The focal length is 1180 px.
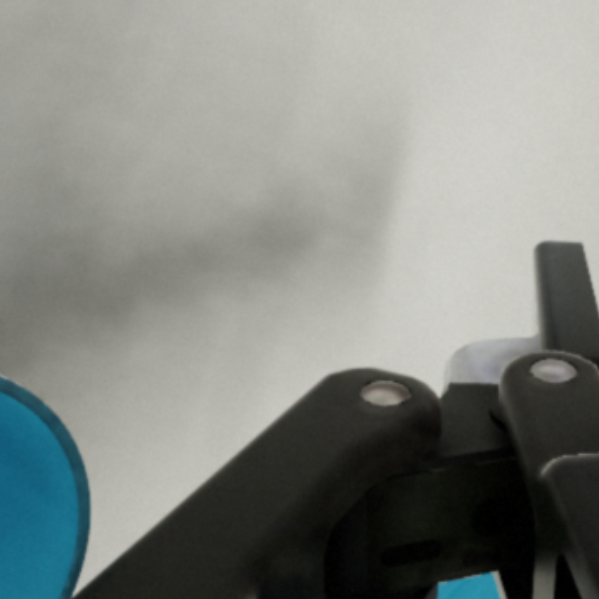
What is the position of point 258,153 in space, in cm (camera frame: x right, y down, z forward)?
(-0.6, -2.3, 18.7)

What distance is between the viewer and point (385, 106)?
0.662 ft

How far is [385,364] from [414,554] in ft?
0.333

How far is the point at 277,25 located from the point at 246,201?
2.8 centimetres

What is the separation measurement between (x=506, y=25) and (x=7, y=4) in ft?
0.323

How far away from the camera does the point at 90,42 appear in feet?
0.532

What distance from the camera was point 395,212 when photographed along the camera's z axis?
212 millimetres

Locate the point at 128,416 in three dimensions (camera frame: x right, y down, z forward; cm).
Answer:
(-2.6, 1.8, 18.8)

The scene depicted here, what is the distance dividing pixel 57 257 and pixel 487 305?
0.100 meters

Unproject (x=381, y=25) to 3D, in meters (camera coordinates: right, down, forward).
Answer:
(0.014, -0.046, 0.195)

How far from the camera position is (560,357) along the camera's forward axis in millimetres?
128

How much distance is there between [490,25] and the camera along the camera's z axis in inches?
8.36

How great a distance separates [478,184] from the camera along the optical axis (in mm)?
225

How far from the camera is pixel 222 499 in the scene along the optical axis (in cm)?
10.7

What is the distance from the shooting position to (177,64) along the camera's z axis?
172mm

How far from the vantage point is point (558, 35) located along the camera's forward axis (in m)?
0.226

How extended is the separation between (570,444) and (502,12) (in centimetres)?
12.2
